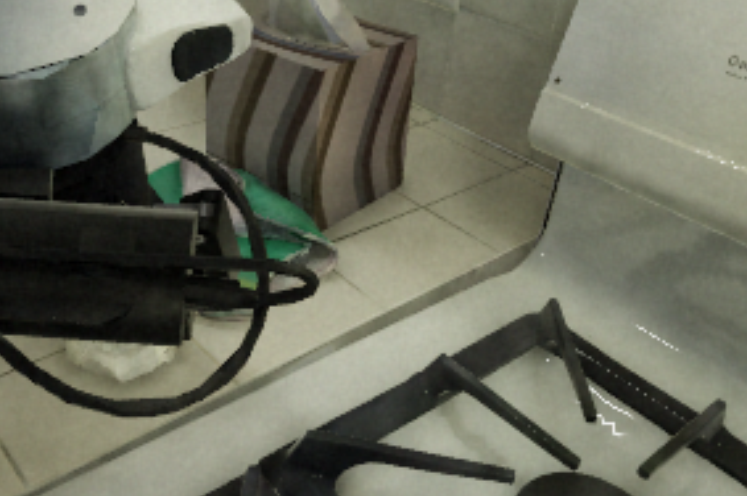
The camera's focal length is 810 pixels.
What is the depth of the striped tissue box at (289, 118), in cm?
61.1
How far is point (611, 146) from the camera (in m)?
0.478
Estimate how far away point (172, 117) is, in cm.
73.4
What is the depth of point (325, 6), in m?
0.544
